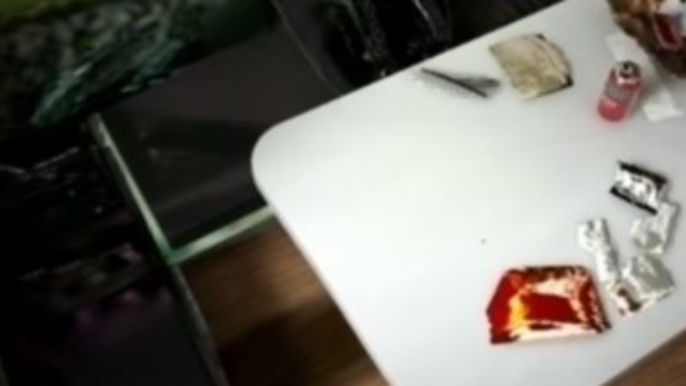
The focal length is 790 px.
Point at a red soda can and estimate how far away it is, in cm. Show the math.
Position in the image: (627, 79)
Opposite edges: (609, 119), (632, 61)
Span in the image = √((632 - 609)² + (119 - 61)²) = 62 px
Actual span ≈ 12.4 cm
Distance = focal length × actual span / span in the image = 790 × 12.4 / 62 = 158.0 cm
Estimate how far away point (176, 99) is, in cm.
185.5
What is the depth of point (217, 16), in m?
1.809
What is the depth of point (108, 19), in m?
1.672
